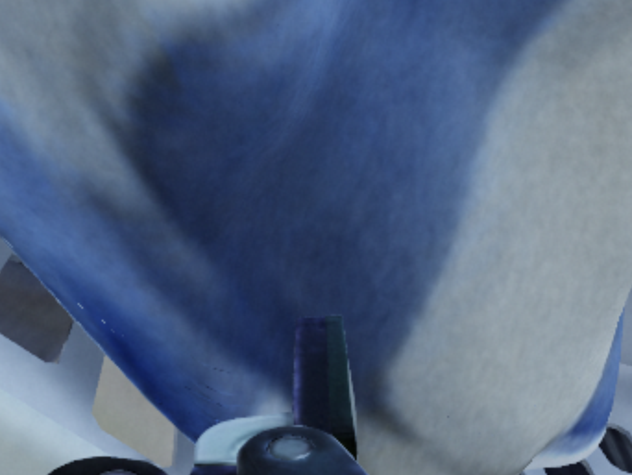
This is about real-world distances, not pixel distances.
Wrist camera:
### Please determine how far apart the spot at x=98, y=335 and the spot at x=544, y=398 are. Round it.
~10 centimeters

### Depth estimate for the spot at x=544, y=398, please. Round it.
~25 centimeters

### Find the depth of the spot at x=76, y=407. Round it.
~25 centimeters

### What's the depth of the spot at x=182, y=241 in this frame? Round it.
~23 centimeters

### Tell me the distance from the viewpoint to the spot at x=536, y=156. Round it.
~24 centimeters

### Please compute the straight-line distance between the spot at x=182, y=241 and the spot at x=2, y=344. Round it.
~5 centimeters

